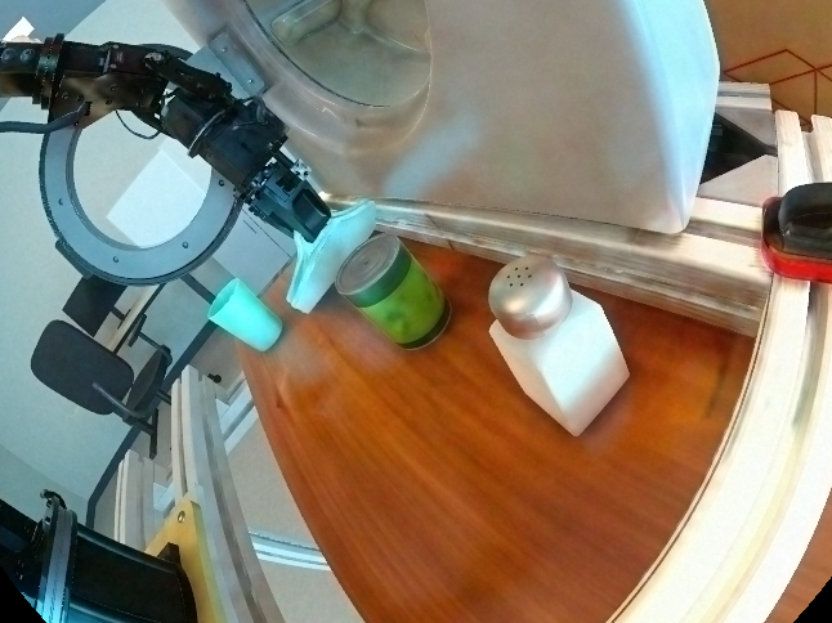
Judging from the image, the green can near (375,285) is about 72 millimetres long.
The real-world width of the green can near (375,285) is close to 42 millimetres.
Between the green can near (375,285) and the white shaker near (558,366), the greater distance from the camera belongs to the green can.
